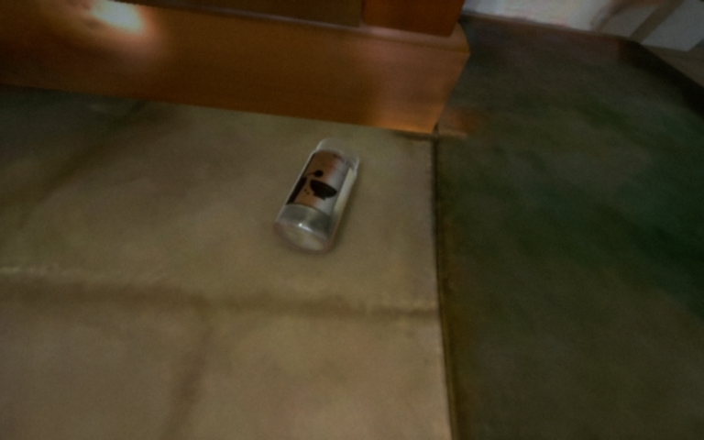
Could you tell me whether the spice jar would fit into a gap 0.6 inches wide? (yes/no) No
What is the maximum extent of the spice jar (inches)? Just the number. 3.8
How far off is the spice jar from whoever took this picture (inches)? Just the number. 5.4
